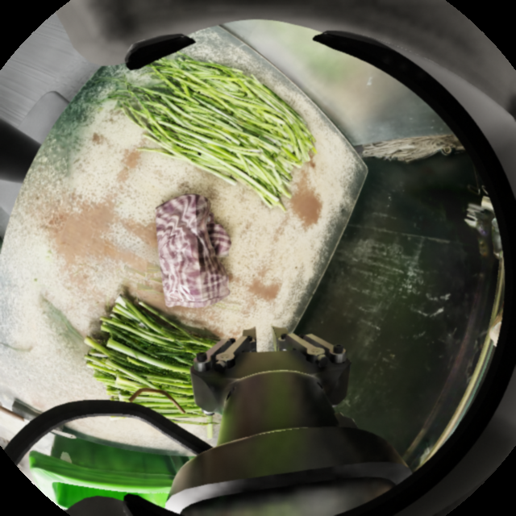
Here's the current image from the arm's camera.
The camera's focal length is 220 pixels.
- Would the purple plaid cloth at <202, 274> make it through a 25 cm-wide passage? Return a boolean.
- true
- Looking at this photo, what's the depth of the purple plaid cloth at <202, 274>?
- 33.4 cm
